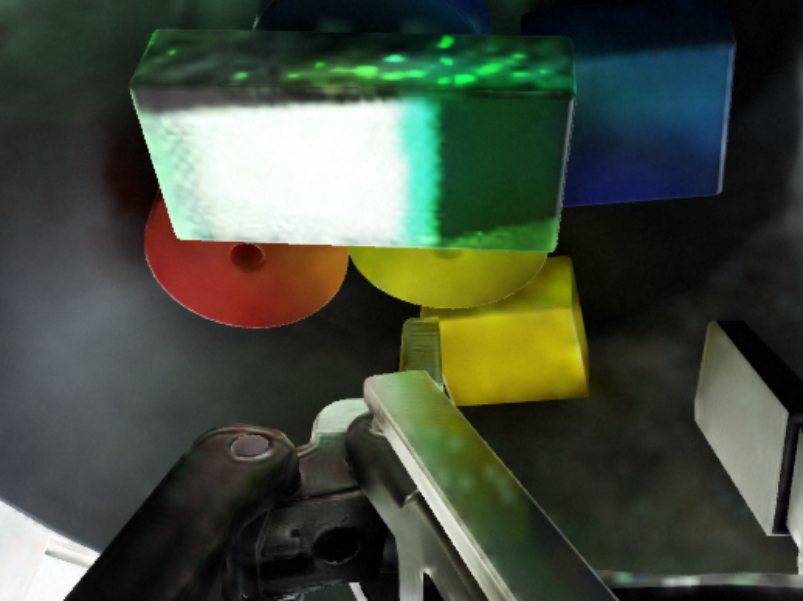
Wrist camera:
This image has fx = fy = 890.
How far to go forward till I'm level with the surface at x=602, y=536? Around 0.6 cm.
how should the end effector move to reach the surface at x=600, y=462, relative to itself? Right by 1.3 cm / down by 3.7 cm / forward by 1.7 cm.
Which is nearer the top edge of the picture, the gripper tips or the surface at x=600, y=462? The gripper tips.
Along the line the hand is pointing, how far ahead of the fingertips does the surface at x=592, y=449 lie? Around 1.9 cm.
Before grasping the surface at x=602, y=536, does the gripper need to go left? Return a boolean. False
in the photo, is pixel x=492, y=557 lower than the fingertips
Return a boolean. True.
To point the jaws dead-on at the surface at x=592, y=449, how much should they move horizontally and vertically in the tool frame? Right by 1.2 cm / down by 3.5 cm.
